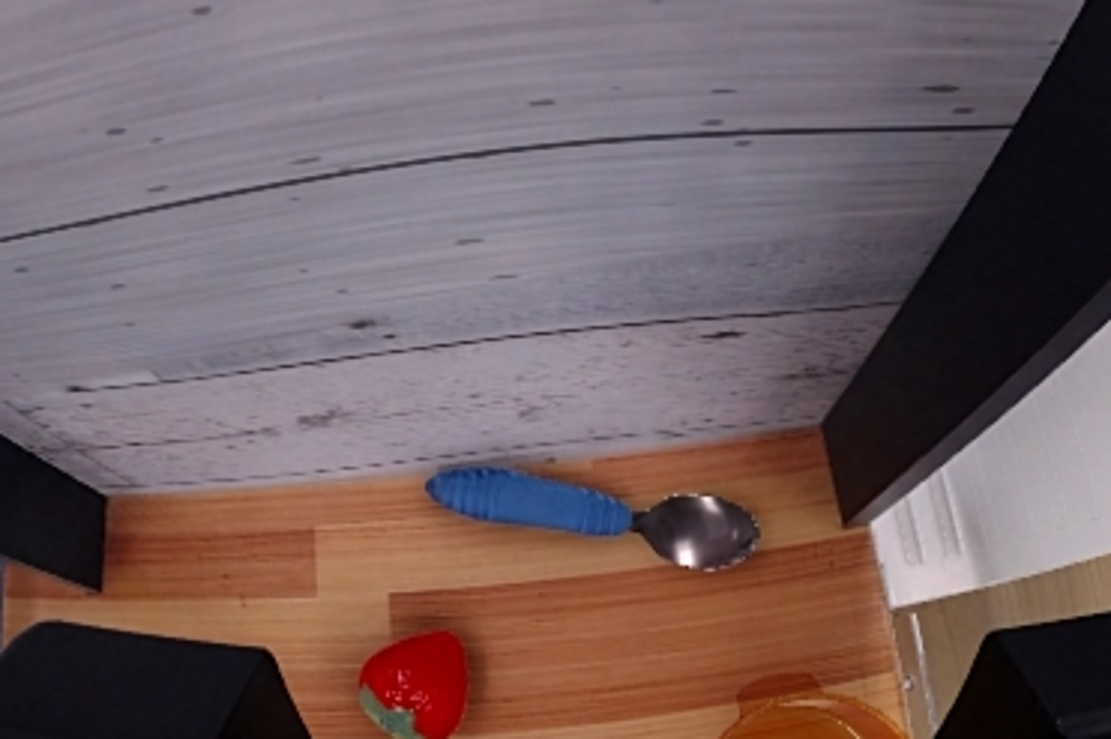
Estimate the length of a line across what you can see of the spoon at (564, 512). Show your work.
Real span ≈ 13.6 cm
Edges: (425, 493), (757, 540)
Apparent span = √((757 − 425)² + (540 − 493)²) = 335 px
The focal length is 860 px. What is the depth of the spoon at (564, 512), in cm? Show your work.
Depth = focal length × real span / apparent span = 860 × 13.6 / 335 = 34.9 cm
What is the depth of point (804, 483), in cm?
35.3
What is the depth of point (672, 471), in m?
0.36
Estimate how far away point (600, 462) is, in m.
0.36
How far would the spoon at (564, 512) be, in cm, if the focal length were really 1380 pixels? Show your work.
Depth = focal length × real span / apparent span = 1380 × 13.6 / 335 = 56.0 cm
